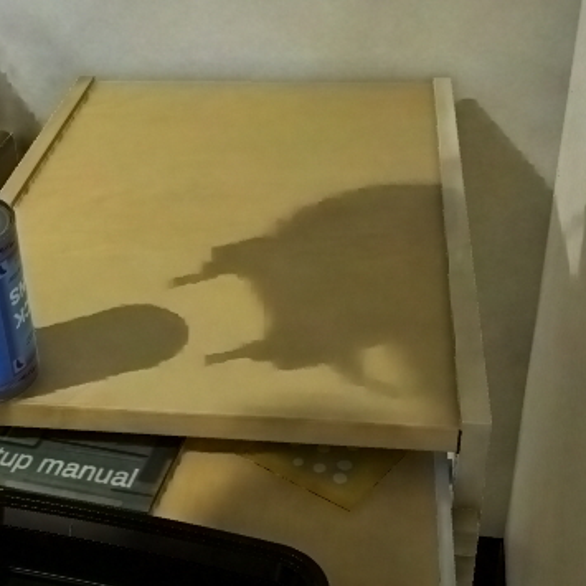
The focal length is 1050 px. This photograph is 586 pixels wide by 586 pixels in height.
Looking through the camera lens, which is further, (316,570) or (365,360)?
(365,360)

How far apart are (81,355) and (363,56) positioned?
21.72 inches

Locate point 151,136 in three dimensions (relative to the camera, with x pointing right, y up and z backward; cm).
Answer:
(-13.5, 14.9, -99.0)

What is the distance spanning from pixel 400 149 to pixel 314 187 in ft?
0.350

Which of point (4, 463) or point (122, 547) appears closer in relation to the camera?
point (122, 547)

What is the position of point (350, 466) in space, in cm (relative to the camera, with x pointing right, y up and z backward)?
(3.5, -10.6, -64.9)

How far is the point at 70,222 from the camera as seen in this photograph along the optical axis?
2.783ft

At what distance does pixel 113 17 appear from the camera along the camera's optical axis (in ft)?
3.672

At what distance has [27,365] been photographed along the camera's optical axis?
25.70 inches

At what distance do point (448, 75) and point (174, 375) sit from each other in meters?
0.570

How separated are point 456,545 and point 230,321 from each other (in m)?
0.210

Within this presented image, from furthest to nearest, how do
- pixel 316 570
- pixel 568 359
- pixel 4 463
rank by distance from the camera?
pixel 568 359
pixel 4 463
pixel 316 570

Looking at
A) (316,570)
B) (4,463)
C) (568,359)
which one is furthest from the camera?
(568,359)

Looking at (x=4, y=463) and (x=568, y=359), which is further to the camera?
(x=568, y=359)

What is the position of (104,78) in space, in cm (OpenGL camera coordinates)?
(-21.0, 23.9, -115.7)

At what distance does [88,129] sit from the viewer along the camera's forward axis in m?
1.006

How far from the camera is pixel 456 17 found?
107.6 centimetres

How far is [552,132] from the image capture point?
1128 millimetres

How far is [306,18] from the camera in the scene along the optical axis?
1.095m

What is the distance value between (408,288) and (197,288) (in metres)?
0.152

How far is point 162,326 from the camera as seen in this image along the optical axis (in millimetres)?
720

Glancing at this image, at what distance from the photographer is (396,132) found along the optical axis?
0.986 m

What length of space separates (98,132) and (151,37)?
0.589 feet
